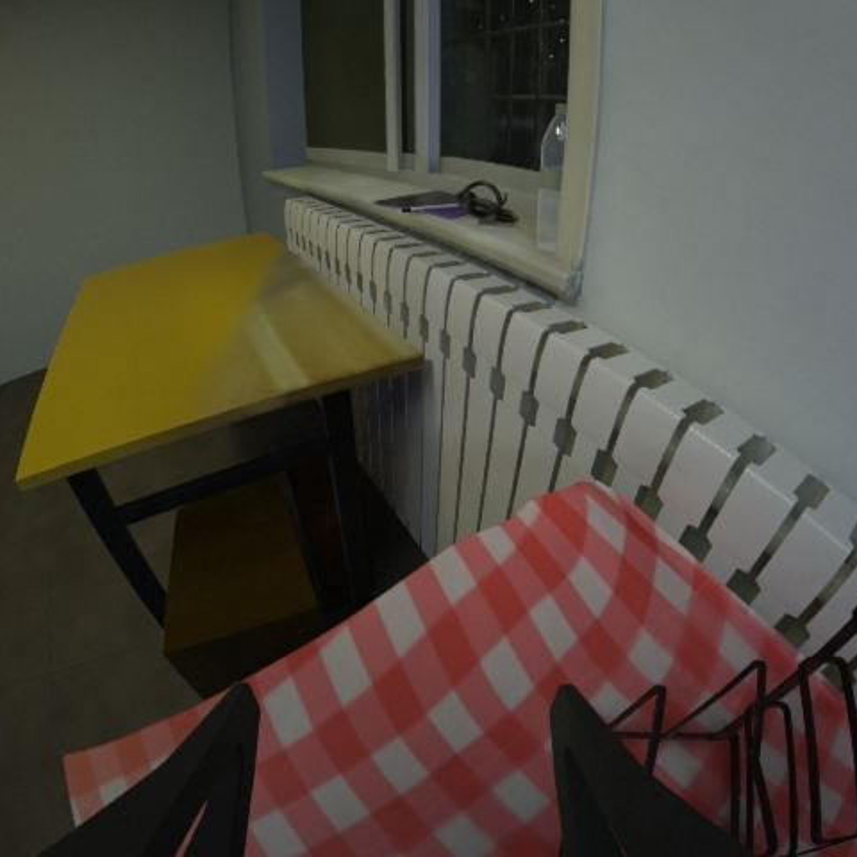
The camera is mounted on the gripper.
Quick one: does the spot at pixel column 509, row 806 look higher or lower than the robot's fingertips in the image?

lower

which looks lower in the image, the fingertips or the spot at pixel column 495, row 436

the fingertips

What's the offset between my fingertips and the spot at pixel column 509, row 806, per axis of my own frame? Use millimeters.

right by 70, down by 248, forward by 52

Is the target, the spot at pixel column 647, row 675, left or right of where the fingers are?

right

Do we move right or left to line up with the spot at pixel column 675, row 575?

right

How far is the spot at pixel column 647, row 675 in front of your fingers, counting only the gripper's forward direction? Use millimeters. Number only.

144

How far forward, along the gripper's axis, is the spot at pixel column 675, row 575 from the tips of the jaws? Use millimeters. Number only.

241

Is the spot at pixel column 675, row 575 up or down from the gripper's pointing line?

down

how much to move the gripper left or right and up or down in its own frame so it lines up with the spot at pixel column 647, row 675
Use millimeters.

right by 199, down by 231

